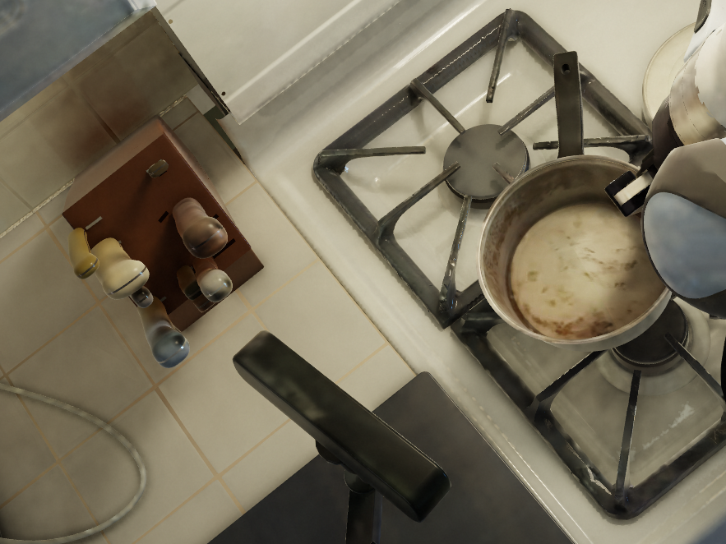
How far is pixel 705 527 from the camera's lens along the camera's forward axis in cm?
96.5

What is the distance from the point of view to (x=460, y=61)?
120.8 cm

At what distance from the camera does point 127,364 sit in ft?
3.775

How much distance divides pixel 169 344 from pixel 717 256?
38.1cm

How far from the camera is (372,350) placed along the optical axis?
1098 millimetres

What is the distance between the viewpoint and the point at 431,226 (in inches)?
46.47

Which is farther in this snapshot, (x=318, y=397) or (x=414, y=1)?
(x=414, y=1)

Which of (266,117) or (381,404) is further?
(266,117)

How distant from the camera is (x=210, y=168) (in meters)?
1.217

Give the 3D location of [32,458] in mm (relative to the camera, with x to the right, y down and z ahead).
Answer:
(-305, 173, 1134)

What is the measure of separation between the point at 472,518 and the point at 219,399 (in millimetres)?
260

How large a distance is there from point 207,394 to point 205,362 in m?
0.031

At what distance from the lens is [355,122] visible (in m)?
1.216

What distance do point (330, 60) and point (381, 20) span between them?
62 mm

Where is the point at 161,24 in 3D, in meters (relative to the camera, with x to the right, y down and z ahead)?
(-0.181, -0.223, 1.108)

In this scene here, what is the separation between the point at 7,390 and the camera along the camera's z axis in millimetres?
1166

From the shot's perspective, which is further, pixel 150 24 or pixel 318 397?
pixel 150 24
